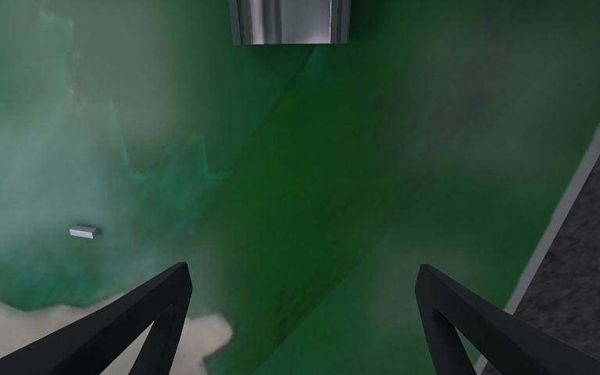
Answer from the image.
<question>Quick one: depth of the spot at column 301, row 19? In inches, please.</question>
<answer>Estimated at 6.6 inches.</answer>
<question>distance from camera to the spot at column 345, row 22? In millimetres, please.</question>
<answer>157 millimetres from the camera.</answer>
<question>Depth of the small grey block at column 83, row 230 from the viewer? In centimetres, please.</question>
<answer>Depth: 26.3 centimetres.</answer>
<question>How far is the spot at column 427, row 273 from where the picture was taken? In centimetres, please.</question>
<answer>It's roughly 9.9 centimetres from the lens.</answer>
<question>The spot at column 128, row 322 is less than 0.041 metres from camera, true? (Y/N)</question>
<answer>N</answer>
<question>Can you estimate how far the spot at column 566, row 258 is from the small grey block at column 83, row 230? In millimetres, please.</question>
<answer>The distance is about 1691 millimetres.</answer>
